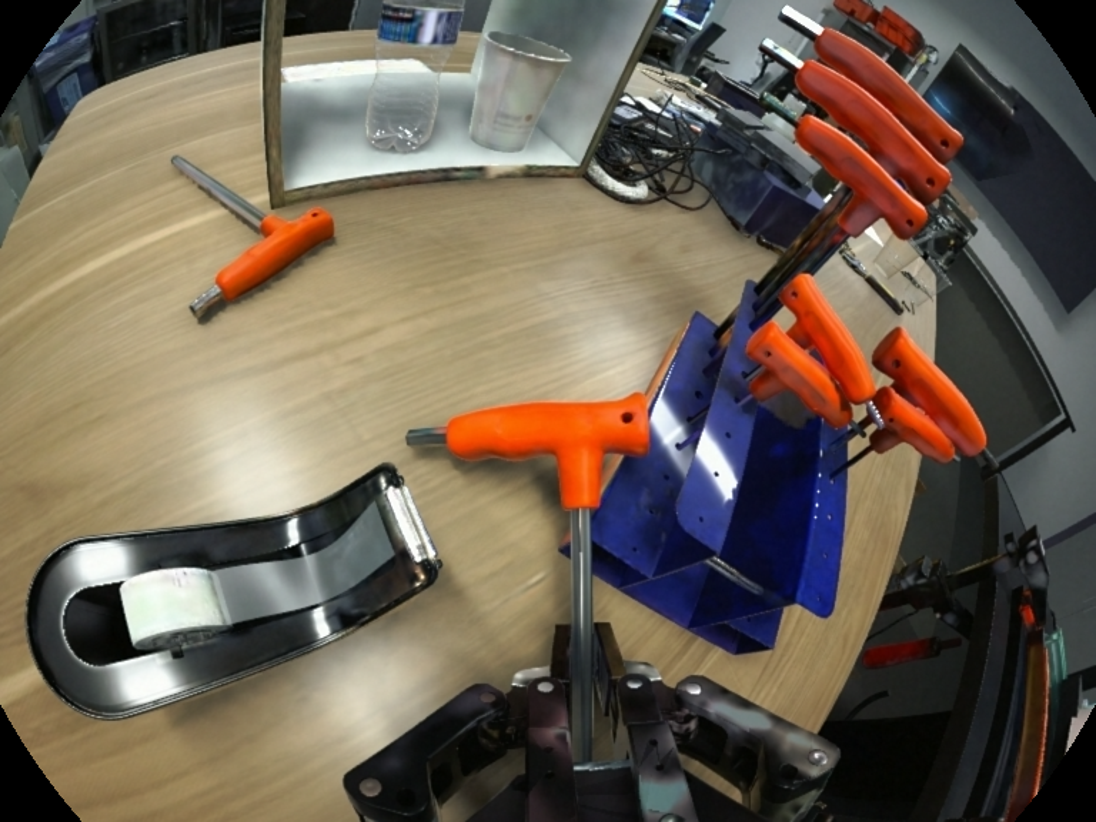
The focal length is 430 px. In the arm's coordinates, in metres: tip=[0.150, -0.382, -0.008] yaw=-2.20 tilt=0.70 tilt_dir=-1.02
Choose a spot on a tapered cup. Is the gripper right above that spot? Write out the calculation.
Tapered cup: pixel (497, 104)
Going straight down, the gripper lands at: (559, 643)
Gap right in the image ≈ -0.078 m
Gap up in the image ≈ 0.397 m
Image right, in the arm's axes = (cos(yaw), sin(yaw)) = (cos(-2.20), sin(-2.20)) = (-0.589, -0.808)
Image up, in the arm's axes = (-sin(yaw), cos(yaw)) = (0.808, -0.589)
Move = gap right * image right + gap up * image up = -0.078 * (-0.589, -0.808) + 0.397 * (0.808, -0.589) = (0.367, -0.171) m
New position = tip + move = (0.150, -0.382) + (0.367, -0.171) = (0.517, -0.553) m
Distance to move = sqrt(0.367^2 + (-0.171)^2) = 0.405 m
Lined up (within 0.02 m)? 0.405 >= 0.02, so no
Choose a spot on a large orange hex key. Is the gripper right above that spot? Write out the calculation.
Large orange hex key: pixel (263, 257)
Going straight down, the gripper lands at: (559, 643)
Gap right in the image ≈ -0.197 m
Gap up in the image ≈ 0.188 m
Image right, in the arm's axes = (cos(yaw), sin(yaw)) = (cos(-2.20), sin(-2.20)) = (-0.589, -0.808)
Image up, in the arm's axes = (-sin(yaw), cos(yaw)) = (0.808, -0.589)
Move = gap right * image right + gap up * image up = -0.197 * (-0.589, -0.808) + 0.188 * (0.808, -0.589) = (0.268, 0.048) m
New position = tip + move = (0.150, -0.382) + (0.268, 0.048) = (0.418, -0.334) m
Distance to move = sqrt(0.268^2 + 0.048^2) = 0.272 m
Lined up (within 0.02 m)? 0.272 >= 0.02, so no
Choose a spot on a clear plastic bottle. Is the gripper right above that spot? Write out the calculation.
Clear plastic bottle: pixel (406, 90)
Going straight down, the gripper lands at: (559, 643)
Gap right in the image ≈ -0.153 m
Gap up in the image ≈ 0.353 m
Image right, in the arm's axes = (cos(yaw), sin(yaw)) = (cos(-2.20), sin(-2.20)) = (-0.589, -0.808)
Image up, in the arm's axes = (-sin(yaw), cos(yaw)) = (0.808, -0.589)
Move = gap right * image right + gap up * image up = -0.153 * (-0.589, -0.808) + 0.353 * (0.808, -0.589) = (0.375, -0.084) m
New position = tip + move = (0.150, -0.382) + (0.375, -0.084) = (0.525, -0.466) m
Distance to move = sqrt(0.375^2 + (-0.084)^2) = 0.384 m
Lined up (within 0.02 m)? 0.384 >= 0.02, so no
